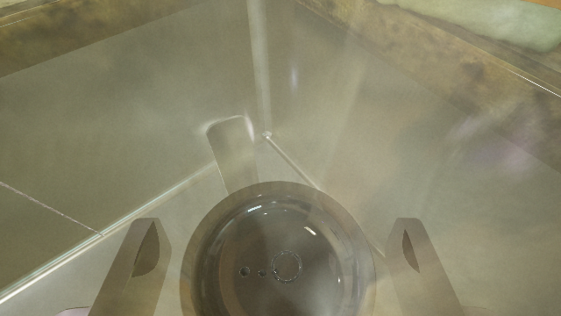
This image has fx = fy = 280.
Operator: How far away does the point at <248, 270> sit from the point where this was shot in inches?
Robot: The point at <248, 270> sits about 4.9 in away.
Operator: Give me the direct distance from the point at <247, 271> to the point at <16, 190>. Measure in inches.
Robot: That's roughly 3.8 in.
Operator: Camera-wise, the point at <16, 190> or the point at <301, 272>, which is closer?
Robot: I'd say the point at <16, 190>.
